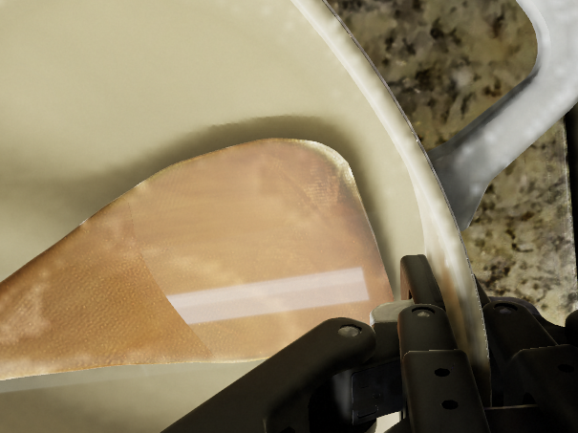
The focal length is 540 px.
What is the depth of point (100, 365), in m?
0.192
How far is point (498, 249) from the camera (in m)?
0.259
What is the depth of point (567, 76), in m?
0.084
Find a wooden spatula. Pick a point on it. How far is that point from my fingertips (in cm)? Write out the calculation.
Where the fingertips would meet: at (431, 283), depth ≈ 17.2 cm
Wooden spatula: at (53, 294), depth ≈ 18.2 cm
Ahead = object depth − fingertip depth = 18.2 − 17.2 = 1.0 cm
Right of the fingertips ≈ -12.5 cm
Down from the fingertips ≈ 0.4 cm
Total distance = √(ahead² + right² + down²) = √(1.0² + (-12.5)² + 0.4²) = 12.5 cm
